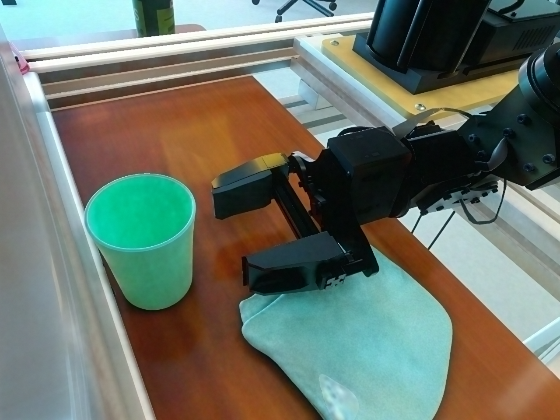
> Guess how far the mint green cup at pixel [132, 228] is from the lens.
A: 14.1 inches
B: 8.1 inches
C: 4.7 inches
B
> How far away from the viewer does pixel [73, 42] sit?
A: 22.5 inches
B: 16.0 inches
B
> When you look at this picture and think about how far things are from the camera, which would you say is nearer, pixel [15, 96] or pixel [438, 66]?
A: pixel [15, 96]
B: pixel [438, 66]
A
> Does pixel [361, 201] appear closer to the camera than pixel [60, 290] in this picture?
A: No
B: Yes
A
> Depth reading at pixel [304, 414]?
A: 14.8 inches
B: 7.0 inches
B
